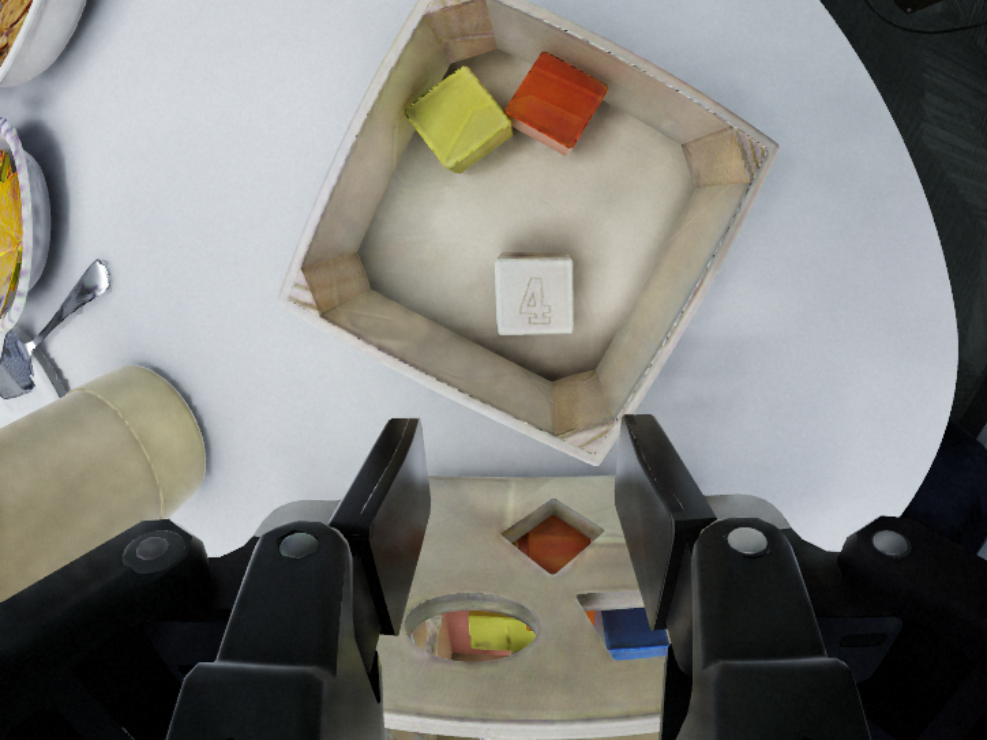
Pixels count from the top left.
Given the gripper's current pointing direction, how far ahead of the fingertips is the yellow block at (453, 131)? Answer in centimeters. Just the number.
9.7
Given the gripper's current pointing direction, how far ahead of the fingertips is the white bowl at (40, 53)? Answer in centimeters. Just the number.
10.7
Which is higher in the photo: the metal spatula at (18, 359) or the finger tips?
the metal spatula at (18, 359)
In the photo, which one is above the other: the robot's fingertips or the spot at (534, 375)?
the spot at (534, 375)
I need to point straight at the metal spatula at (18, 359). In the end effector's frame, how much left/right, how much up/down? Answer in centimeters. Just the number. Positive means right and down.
[-37.7, 3.3]
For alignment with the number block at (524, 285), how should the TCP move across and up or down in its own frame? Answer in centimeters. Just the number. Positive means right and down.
[0.1, -1.9]
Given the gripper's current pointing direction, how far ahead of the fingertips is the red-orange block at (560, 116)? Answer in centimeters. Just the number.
9.5
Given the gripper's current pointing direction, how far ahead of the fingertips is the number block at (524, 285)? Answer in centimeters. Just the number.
9.5
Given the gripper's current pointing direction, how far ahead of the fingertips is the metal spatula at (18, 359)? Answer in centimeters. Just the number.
12.0
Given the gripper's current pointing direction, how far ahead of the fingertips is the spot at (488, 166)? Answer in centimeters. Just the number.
12.5
